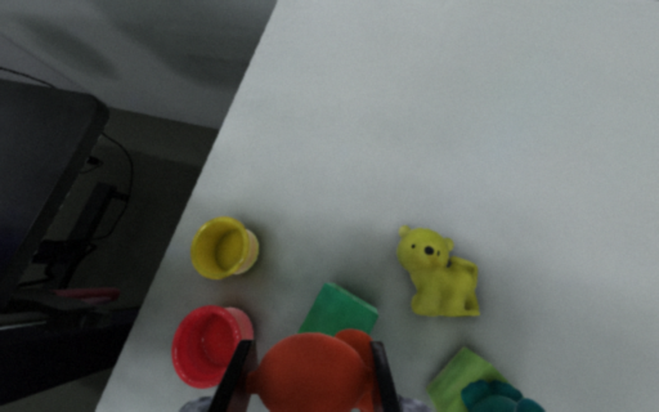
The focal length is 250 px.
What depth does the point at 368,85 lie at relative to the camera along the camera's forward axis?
13.20 inches

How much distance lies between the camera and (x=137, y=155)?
113.6cm

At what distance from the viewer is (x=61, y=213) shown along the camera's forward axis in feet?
3.62

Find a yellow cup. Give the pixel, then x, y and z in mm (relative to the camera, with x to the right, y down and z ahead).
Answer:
(227, 234), at (-121, 34, 296)

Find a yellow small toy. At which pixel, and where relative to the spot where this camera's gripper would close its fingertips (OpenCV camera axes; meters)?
(431,278), offset (0.102, -0.007, 0.098)

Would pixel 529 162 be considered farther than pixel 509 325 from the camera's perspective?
Yes

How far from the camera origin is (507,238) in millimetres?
258

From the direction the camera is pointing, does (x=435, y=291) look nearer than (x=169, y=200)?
Yes

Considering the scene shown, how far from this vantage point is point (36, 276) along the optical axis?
1032 millimetres

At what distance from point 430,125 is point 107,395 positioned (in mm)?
476

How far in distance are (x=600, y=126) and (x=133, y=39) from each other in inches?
39.69

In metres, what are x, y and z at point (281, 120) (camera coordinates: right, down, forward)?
(-0.066, -0.116, 0.339)

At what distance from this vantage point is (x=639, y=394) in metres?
0.21

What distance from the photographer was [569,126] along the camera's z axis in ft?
0.93

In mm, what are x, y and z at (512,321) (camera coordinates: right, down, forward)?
(175, 110, 238)

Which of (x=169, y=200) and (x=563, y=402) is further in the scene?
(x=169, y=200)

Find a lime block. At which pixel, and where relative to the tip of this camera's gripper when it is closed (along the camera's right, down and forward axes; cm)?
[467,368], offset (12.2, 6.0, 7.5)

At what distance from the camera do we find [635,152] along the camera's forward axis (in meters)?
0.27

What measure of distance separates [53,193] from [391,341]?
343 mm

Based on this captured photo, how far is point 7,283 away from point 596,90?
61.8 centimetres
